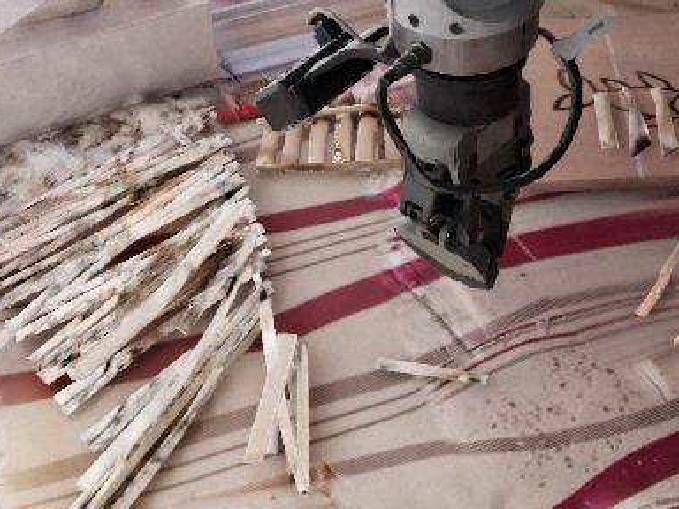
By my estimate, the short strip seen at (x=396, y=364) is 83.3 cm from the camera.
The distance from the short strip seen at (x=396, y=364) to the surface at (x=2, y=135) is 36.8 cm.
From where the picture was taken, the board seen at (x=612, y=62) is about 103.7 cm away.
Straight-line distance, the surface at (x=379, y=27) to the board seen at (x=612, y=62): 32.7 cm.
From the lens, the surface at (x=379, y=27) is about 76.4 cm away.
The surface at (x=448, y=232) appears at a camera distance of 77.9 cm.
The estimated depth of the surface at (x=101, y=239) from the camera is 91.0 cm.
